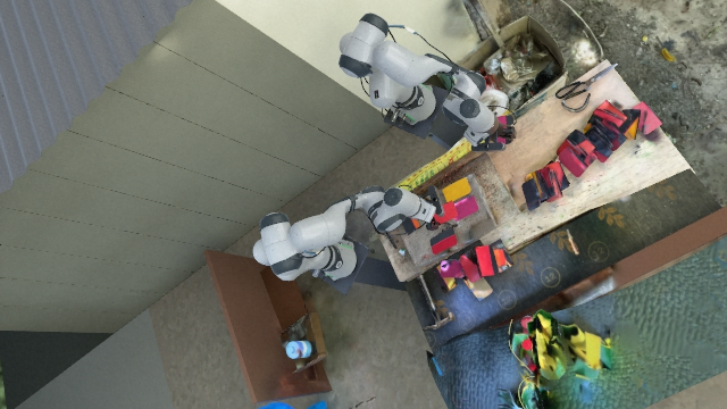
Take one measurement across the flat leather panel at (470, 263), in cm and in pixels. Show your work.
Actual size ≈ 11.3 cm
Edge pixels: (465, 253), (478, 279)
Size in the image = sqrt((478 - 465)^2 + (279 - 253)^2) = 29 px
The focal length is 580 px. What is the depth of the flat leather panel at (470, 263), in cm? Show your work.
Distance from the camera = focal length * actual size / size in the image = 580 * 11.3 / 29 = 226.0 cm
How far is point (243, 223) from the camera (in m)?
3.823
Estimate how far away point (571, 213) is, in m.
2.164
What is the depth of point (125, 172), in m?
2.941
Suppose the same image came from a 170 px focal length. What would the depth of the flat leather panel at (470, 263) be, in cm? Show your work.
Distance from the camera = focal length * actual size / size in the image = 170 * 11.3 / 29 = 66.2 cm
